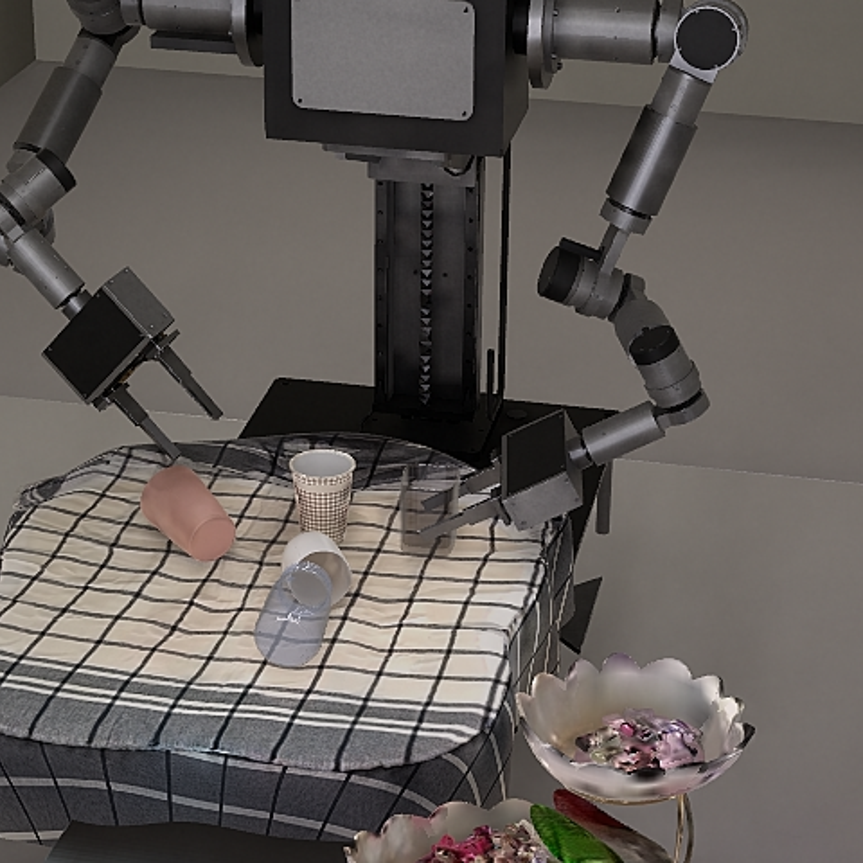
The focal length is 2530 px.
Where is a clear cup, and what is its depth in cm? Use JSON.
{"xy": [432, 507], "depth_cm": 276.4}
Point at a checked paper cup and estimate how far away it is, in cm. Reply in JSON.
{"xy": [313, 468], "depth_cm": 283.2}
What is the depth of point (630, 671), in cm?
224.6
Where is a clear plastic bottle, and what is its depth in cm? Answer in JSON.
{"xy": [288, 617], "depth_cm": 254.9}
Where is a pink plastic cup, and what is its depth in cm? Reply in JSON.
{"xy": [180, 493], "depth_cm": 278.8}
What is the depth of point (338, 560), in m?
2.732
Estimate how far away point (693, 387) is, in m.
2.704
